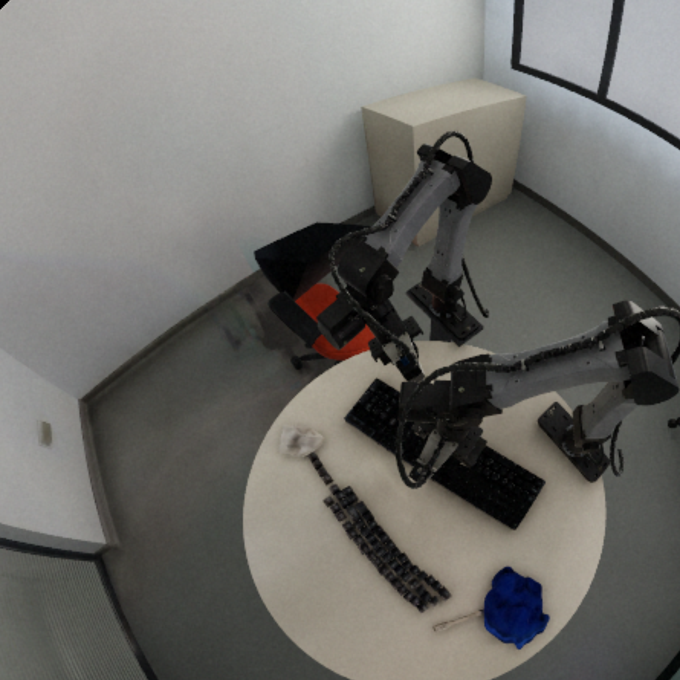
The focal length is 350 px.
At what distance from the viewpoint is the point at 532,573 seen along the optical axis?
499 mm

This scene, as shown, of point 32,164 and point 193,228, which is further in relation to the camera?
point 193,228

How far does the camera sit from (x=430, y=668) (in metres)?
0.439

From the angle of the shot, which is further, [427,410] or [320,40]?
[320,40]

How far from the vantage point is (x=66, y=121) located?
88.4 cm

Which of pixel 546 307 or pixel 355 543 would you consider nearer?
pixel 355 543

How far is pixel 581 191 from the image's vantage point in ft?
5.481

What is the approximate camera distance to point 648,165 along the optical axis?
3.729ft

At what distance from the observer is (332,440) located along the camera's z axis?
73.8 cm

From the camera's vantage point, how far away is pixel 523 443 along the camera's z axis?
25.43 inches

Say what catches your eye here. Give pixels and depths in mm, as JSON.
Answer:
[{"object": "blue cloth", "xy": [511, 599], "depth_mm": 457}, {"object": "crumpled white tissue", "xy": [298, 445], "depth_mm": 723}]

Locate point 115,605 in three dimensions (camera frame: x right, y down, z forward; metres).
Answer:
(-1.204, 1.343, 1.143)

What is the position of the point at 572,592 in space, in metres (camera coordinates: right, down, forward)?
(0.461, 0.515, 0.452)

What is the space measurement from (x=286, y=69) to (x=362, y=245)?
136.6 cm

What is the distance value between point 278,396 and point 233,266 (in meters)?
0.826

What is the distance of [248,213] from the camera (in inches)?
68.51

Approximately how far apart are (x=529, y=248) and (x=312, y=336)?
1573 millimetres

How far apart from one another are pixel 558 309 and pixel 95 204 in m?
2.360
